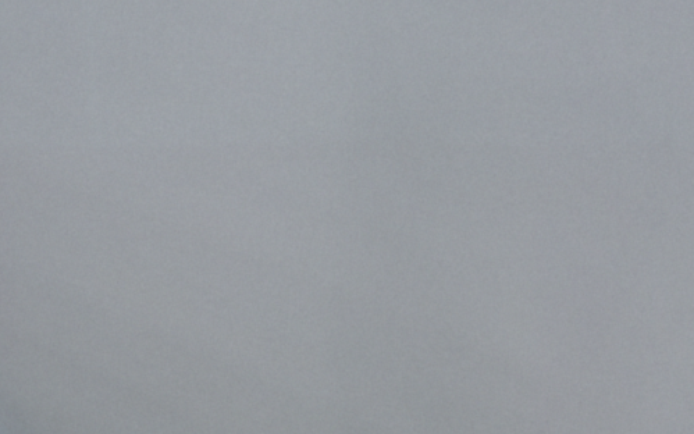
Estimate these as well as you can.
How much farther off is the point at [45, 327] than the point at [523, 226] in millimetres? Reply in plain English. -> The depth offset of the point at [45, 327] relative to the point at [523, 226] is 68 mm.
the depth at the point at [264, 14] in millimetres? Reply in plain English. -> Seen from the camera, the point at [264, 14] lies at a depth of 232 mm.
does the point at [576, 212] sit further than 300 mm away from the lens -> No
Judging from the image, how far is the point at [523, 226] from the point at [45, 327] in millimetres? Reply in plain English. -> Measured in 3D, the distance from the point at [523, 226] to the point at [45, 327] is 102 mm.
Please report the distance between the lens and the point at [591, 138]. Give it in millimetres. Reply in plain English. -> Looking through the camera, the point at [591, 138] is about 203 mm away.
